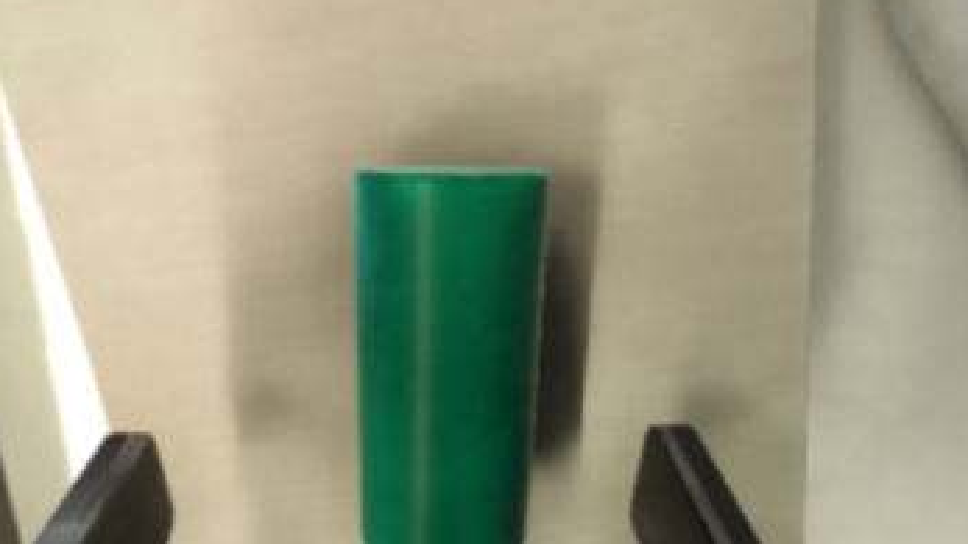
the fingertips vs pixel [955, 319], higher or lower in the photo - Lower
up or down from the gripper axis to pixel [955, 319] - Down
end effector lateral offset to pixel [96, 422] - Left 0.093 m
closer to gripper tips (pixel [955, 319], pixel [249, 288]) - Pixel [249, 288]
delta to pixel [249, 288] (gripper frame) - Left 0.028 m, then up 0.022 m, then forward 0.016 m
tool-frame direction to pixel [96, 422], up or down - Down
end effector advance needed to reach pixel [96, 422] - 0.067 m
